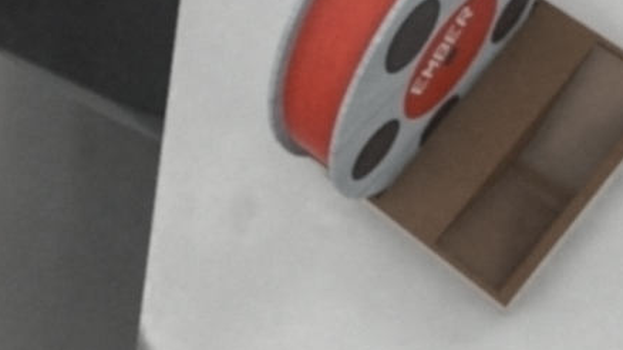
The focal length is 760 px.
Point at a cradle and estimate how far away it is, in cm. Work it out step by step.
Pixel: (482, 198)
Edges: (429, 258), (605, 37)
Apparent size = √((605 - 429)² + (258 - 37)²) = 283 px
Physical size ≈ 15.5 cm
Depth = focal length · physical size / apparent size = 760 · 15.5 / 283 = 41.6 cm
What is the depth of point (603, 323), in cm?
42.8
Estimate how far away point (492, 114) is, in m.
0.415
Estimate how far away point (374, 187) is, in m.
0.401
